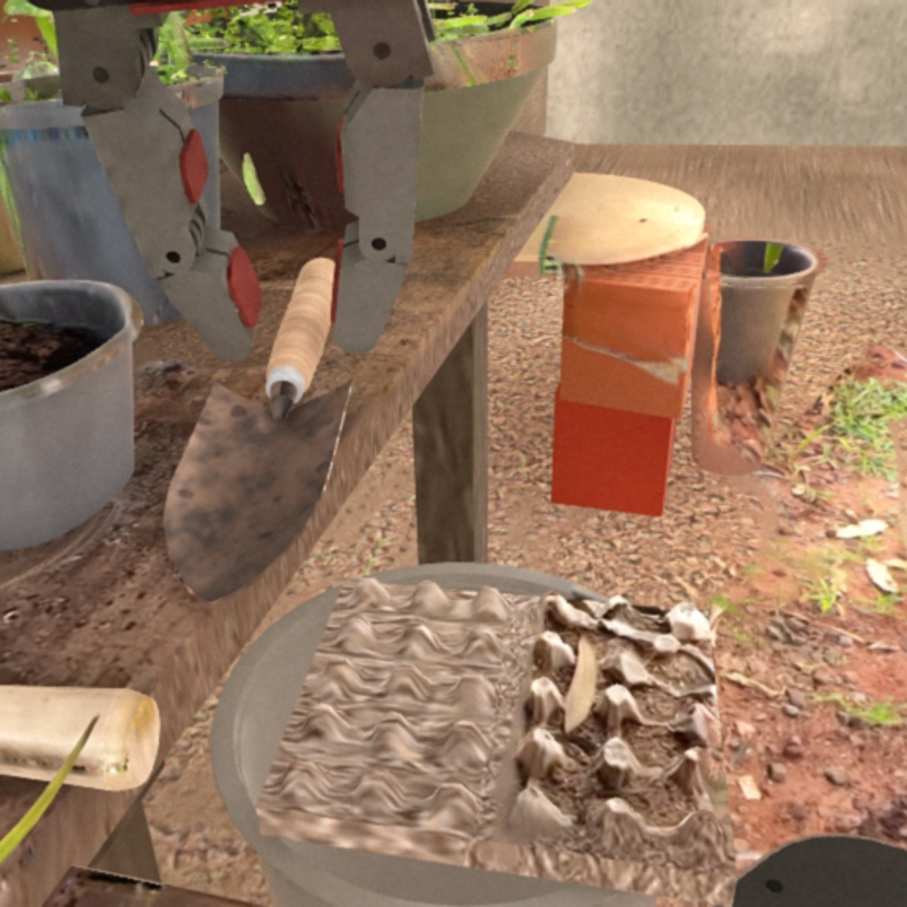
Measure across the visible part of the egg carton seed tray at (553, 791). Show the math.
Physical size ≈ 27.1 cm
Opposite edges: (301, 691), (724, 756)
Size in pixels = √((724 - 301)² + (756 - 691)²) = 428 px
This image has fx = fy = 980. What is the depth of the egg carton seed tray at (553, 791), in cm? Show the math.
Depth = focal length · physical size / size in pixels = 980 · 27.1 / 428 = 62.1 cm
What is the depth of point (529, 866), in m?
0.563
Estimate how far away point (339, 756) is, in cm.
62.5
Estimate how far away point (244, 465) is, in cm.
37.3
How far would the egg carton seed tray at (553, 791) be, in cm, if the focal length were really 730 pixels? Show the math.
Depth = focal length · physical size / size in pixels = 730 · 27.1 / 428 = 46.2 cm
